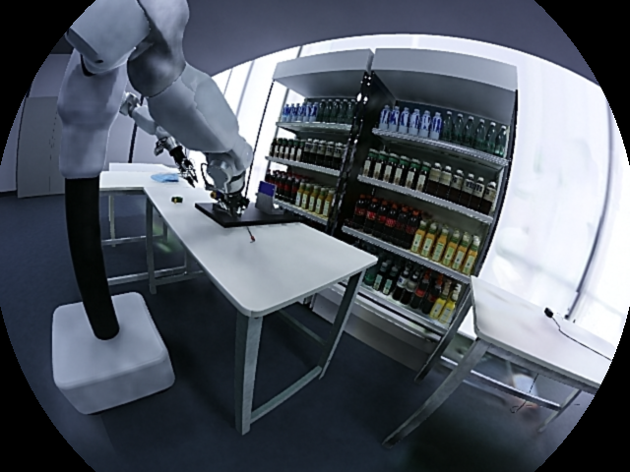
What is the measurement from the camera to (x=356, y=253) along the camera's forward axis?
81.6 cm

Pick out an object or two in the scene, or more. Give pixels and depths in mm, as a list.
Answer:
- table [517,319]: 519 mm
- plate [259,218]: 862 mm
- bracket [266,188]: 969 mm

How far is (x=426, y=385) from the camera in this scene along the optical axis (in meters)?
1.012

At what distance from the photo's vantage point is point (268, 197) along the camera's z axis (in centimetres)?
96.4

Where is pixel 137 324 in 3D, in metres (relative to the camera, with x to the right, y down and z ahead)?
(-0.747, 0.370, 0.672)

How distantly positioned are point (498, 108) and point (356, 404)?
74.58 inches

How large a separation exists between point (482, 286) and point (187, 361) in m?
1.442

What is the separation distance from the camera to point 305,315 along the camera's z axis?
1.525 metres

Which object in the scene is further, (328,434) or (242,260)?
(328,434)

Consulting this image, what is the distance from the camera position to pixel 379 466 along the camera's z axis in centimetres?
53.0

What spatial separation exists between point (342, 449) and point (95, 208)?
125.8 cm

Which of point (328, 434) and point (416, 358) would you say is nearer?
point (328, 434)

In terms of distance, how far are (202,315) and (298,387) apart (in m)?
0.766

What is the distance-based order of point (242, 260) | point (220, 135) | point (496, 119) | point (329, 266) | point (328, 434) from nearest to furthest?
point (220, 135)
point (242, 260)
point (329, 266)
point (328, 434)
point (496, 119)

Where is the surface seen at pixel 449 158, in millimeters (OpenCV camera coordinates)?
(972, -559, 1339)

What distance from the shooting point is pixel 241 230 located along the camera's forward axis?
748mm

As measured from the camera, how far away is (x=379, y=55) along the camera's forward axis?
1062 millimetres

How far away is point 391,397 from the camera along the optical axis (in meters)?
0.923
